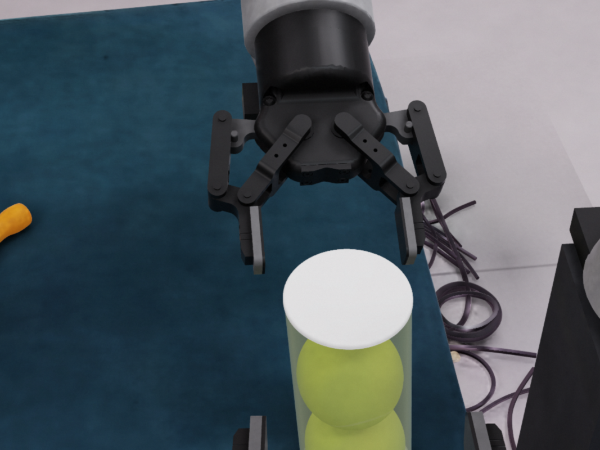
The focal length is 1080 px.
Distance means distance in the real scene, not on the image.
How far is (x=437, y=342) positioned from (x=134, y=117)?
36.2 cm

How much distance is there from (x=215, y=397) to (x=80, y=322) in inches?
4.98

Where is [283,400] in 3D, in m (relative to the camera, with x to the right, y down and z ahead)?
(-0.012, 0.122, 0.753)

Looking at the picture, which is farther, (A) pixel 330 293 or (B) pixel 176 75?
(B) pixel 176 75

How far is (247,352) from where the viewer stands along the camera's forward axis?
78.4 cm

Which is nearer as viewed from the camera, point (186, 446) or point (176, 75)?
point (186, 446)

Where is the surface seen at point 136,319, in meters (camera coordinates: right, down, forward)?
(-0.122, 0.070, 0.808)

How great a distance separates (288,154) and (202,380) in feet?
0.636

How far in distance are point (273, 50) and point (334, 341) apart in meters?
0.207

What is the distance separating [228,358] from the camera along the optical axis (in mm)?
780

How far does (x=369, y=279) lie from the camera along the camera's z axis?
608 mm

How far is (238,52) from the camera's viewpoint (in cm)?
104.7

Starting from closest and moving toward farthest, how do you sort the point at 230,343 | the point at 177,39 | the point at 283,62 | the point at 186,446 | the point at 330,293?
1. the point at 330,293
2. the point at 283,62
3. the point at 186,446
4. the point at 230,343
5. the point at 177,39

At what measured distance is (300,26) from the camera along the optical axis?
680mm

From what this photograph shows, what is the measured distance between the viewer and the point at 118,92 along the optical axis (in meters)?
1.004

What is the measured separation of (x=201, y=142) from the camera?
95.2 centimetres

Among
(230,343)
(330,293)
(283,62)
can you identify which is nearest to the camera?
(330,293)

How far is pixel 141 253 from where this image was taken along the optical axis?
0.856 metres

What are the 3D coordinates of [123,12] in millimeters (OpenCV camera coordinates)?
(-179, -216, 1099)

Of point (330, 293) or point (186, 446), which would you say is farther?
point (186, 446)

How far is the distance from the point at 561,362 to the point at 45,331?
0.410 metres

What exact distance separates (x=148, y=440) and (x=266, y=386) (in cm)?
9.1

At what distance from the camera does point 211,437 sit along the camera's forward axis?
732mm
